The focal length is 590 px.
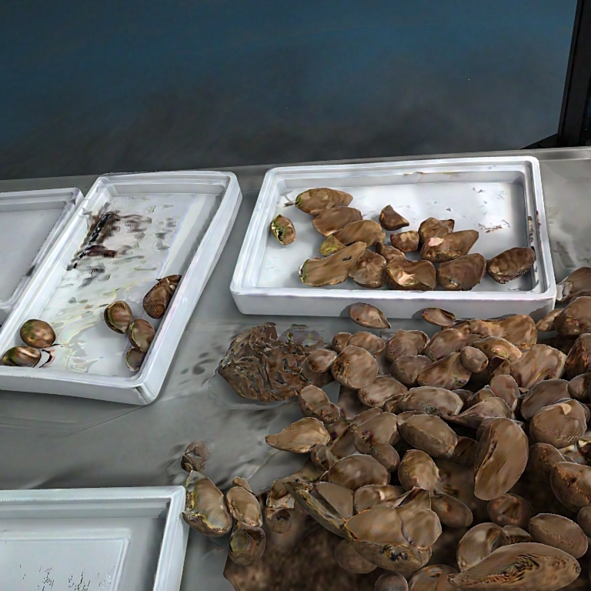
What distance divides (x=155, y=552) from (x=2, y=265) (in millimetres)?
654

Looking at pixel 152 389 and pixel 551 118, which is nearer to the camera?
pixel 152 389

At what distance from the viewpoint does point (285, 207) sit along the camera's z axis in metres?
1.028

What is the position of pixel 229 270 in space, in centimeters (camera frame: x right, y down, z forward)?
(-11.0, -4.2, 98.2)

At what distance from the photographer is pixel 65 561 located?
0.700 metres

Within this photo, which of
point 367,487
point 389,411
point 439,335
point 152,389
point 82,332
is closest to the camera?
point 367,487

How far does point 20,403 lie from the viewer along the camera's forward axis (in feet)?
2.907

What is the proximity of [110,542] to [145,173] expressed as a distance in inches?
26.83

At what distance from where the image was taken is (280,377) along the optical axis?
0.802 m

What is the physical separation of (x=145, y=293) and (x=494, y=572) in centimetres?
67.1

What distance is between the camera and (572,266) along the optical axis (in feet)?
2.770

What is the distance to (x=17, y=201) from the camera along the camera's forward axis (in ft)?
3.874

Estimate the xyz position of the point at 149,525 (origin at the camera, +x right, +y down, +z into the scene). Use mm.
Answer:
(-176, 278, 709)

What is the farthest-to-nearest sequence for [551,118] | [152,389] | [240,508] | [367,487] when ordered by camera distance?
1. [551,118]
2. [152,389]
3. [240,508]
4. [367,487]

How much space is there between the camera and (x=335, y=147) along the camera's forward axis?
2.480 metres

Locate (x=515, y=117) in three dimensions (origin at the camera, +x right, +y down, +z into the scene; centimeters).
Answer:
(88.9, -71.9, 236.5)

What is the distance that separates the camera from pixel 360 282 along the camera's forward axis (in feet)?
2.780

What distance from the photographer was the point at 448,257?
84.9 cm

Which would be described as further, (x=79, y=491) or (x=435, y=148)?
(x=435, y=148)

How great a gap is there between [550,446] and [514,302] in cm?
26.1

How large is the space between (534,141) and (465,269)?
1.678 m

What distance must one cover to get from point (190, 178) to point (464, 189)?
497 millimetres

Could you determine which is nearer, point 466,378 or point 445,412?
point 445,412
